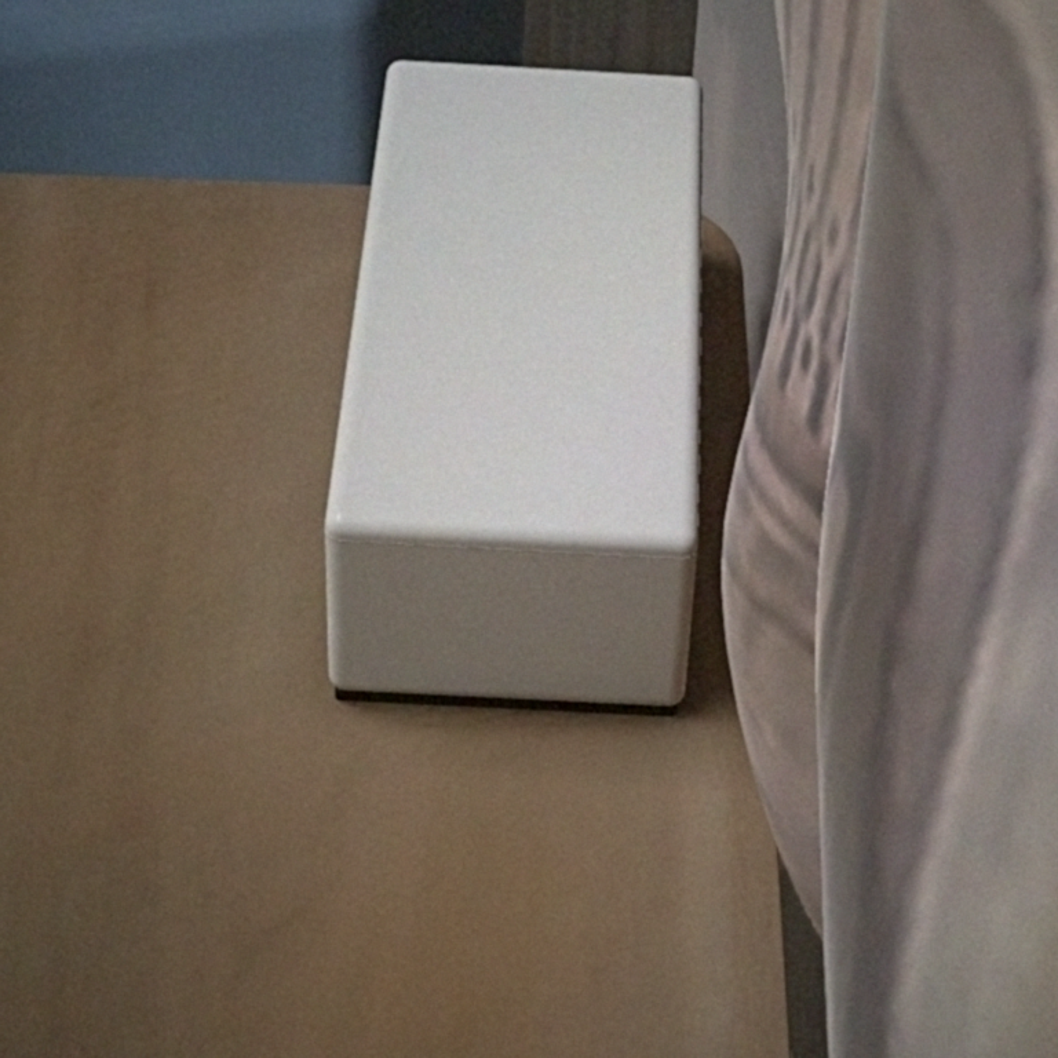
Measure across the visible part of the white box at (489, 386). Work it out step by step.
Physical span ≈ 6.4 cm
Endpoints: (345, 379), (699, 397)
Span in the image = sqrt((699 - 345)^2 + (397 - 379)^2) = 354 px
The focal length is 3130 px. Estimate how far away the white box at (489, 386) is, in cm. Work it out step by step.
Depth = focal length * physical span / span in the image = 3130 * 6.4 / 354 = 56.6 cm
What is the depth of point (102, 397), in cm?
62.3
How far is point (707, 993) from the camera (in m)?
0.524
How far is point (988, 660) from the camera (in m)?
0.245
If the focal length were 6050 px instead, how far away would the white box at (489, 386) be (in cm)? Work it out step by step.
Depth = focal length * physical span / span in the image = 6050 * 6.4 / 354 = 109.4 cm
